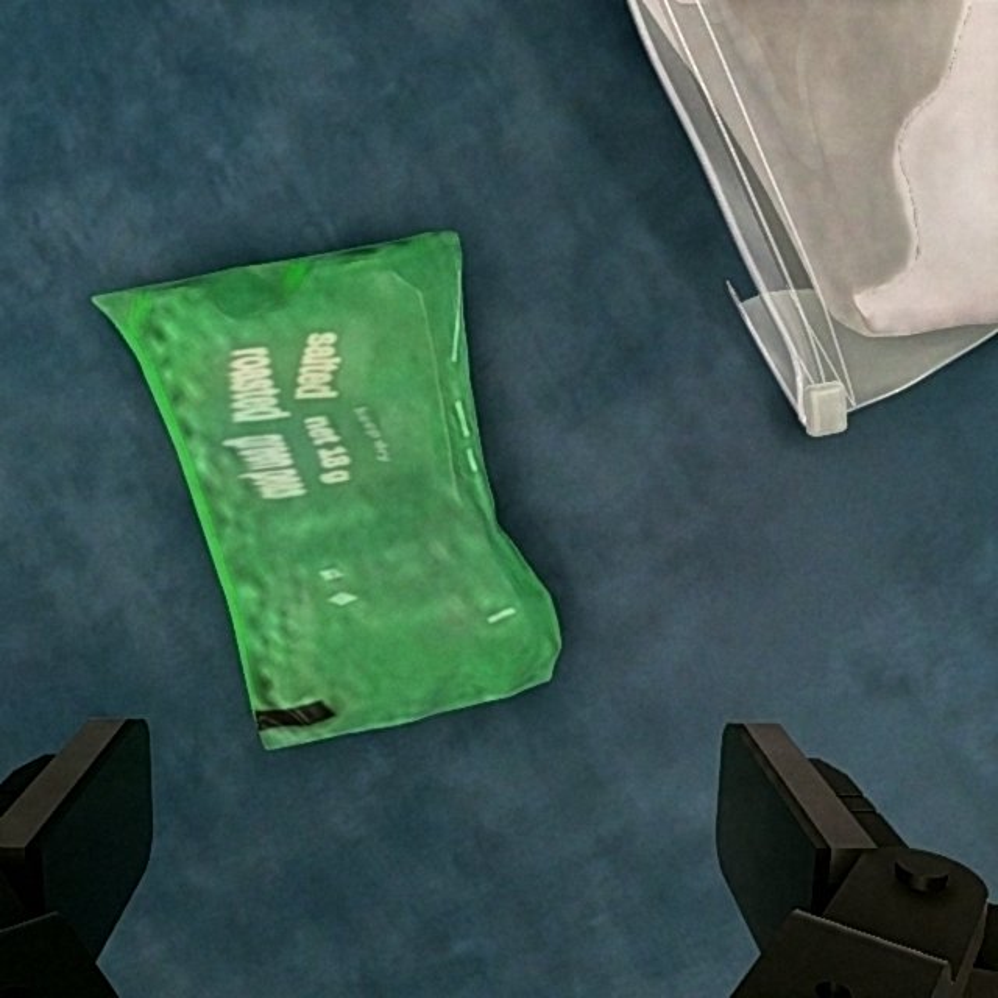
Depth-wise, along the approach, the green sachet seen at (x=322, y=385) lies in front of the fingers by 6.5 cm.
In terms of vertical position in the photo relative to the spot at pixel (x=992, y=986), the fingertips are further up.
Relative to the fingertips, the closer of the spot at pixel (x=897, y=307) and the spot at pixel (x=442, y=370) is the spot at pixel (x=442, y=370).
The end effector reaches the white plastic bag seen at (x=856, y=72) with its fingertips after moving 6.7 cm to the right, 10.2 cm up and 3.2 cm forward.
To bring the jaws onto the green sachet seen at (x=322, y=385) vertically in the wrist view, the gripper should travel 5.0 cm up.
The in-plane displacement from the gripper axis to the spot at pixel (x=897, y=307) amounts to 8.3 cm to the right and 6.5 cm up.
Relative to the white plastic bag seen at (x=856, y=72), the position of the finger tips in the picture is lower.
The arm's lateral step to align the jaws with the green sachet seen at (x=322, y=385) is 2.3 cm to the left.
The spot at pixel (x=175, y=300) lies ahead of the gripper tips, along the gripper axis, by 6.8 cm.
